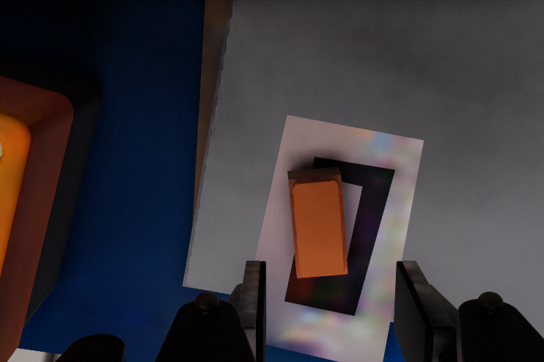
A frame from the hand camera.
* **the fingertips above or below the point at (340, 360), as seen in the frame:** Above
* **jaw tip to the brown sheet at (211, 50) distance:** 0.082 m
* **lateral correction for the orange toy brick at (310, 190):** Left by 0.004 m
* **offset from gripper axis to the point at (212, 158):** Left by 0.034 m / up by 0.028 m
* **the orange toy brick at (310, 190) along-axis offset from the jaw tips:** 0.030 m
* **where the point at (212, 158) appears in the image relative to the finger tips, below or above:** Above
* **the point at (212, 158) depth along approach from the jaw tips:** 0.041 m
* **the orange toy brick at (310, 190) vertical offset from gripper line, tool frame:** Up by 0.021 m
